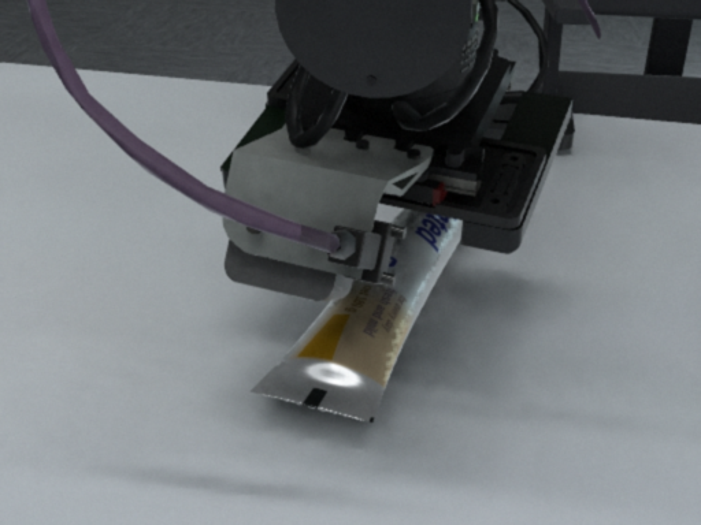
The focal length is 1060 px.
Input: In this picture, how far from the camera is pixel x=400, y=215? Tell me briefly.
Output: Close to 51.2 cm.
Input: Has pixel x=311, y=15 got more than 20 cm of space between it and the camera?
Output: Yes.
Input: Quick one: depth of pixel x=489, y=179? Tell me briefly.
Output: 41.1 cm, roughly.
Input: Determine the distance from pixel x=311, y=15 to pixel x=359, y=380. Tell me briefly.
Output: It comes to 15.7 cm.
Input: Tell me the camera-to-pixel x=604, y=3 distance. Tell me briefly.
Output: That's 163.3 cm.
